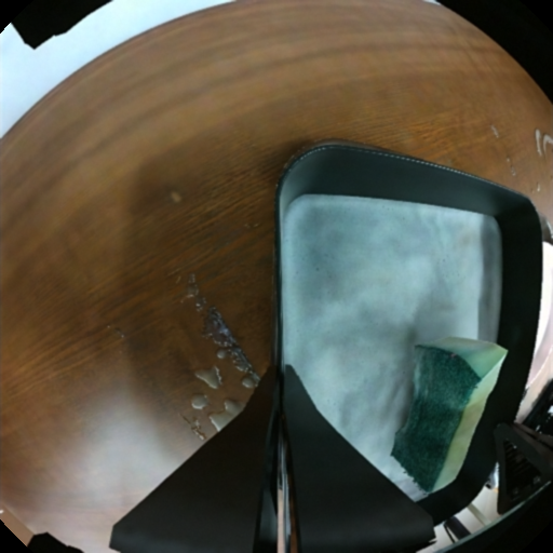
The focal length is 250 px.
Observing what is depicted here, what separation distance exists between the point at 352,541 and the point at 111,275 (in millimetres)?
188

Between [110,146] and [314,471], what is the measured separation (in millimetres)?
215

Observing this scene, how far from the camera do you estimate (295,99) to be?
161 mm

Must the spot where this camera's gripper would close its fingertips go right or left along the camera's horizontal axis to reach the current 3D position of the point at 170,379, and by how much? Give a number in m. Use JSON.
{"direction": "left", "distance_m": 0.080}

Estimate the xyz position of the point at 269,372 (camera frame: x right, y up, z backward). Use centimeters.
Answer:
(-0.2, -3.4, -8.5)

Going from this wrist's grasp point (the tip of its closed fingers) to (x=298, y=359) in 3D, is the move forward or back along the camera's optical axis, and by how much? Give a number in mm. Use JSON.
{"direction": "forward", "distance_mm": 24}

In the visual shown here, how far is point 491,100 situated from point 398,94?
192 mm

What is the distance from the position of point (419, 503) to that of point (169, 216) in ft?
1.05

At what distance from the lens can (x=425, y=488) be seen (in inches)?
3.49

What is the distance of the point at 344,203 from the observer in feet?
0.38

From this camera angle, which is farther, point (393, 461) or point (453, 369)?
point (393, 461)

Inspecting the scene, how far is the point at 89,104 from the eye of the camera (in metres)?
0.14

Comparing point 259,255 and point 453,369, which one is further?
point 259,255

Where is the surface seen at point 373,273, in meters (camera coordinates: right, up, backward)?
(0.049, 0.001, -0.122)

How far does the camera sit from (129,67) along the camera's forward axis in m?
0.14

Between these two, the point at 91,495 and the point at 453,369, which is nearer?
the point at 453,369

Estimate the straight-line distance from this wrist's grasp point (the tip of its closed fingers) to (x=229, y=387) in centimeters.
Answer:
9.4

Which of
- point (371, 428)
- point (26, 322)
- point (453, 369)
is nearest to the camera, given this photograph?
point (453, 369)

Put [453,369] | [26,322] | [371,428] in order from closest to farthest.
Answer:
1. [453,369]
2. [371,428]
3. [26,322]

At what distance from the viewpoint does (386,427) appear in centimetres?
12.4

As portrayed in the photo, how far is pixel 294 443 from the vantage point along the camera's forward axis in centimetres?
4.3

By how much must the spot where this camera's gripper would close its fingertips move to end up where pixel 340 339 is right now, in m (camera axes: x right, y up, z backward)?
(0.030, 0.009, -0.027)

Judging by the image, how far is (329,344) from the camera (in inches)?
4.76

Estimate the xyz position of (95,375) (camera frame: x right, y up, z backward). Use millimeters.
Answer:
(-144, -79, -156)

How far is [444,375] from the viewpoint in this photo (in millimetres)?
95

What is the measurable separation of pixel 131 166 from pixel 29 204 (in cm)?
10.7

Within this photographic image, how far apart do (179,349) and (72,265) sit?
105 mm
